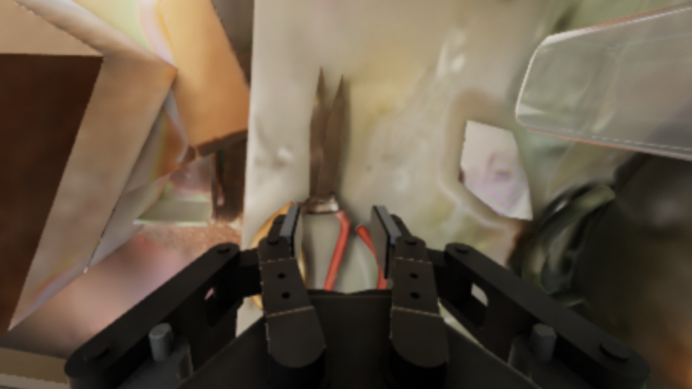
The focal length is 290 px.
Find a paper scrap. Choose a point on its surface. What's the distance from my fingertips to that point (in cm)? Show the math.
Where the fingertips would meet: pixel (337, 228), depth ≈ 15.8 cm
Paper scrap: pixel (486, 173), depth ≈ 21.4 cm
Ahead = object depth − fingertip depth = 21.4 − 15.8 = 5.6 cm
Right of the fingertips ≈ 11.4 cm
Down from the fingertips ≈ -2.8 cm
Total distance = √(ahead² + right² + down²) = √(5.6² + 11.4² + (-2.8)²) = 13.0 cm
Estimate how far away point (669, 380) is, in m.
0.188
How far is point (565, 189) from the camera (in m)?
0.223
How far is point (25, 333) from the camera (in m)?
1.079
